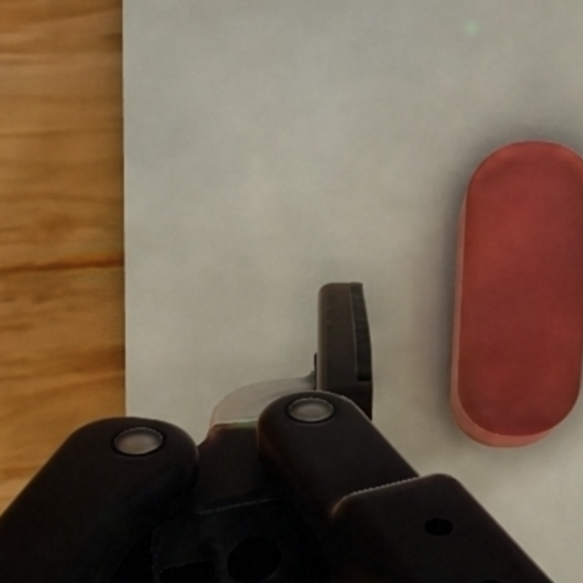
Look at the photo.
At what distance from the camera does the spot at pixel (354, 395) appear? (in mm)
129

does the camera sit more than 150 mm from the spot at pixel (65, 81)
Yes.

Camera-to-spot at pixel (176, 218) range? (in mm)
186

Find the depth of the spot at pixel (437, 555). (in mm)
88

